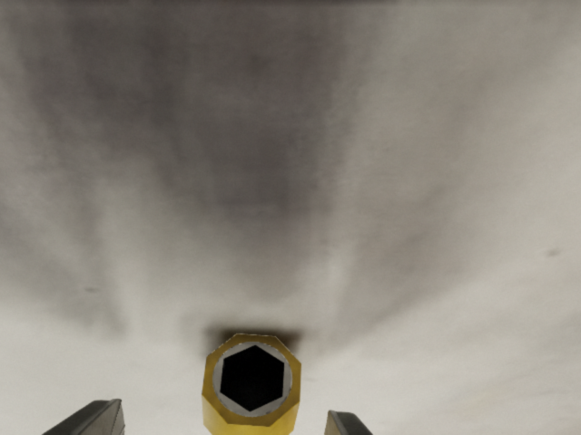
* **farthest of the spot at x=544, y=216 and the yellow sleeve at x=257, y=379:** the yellow sleeve at x=257, y=379
* **the spot at x=87, y=336 z distance from camera:** 156 millimetres
* **nearer the camera, the spot at x=357, y=410 or the spot at x=253, y=297:** the spot at x=253, y=297
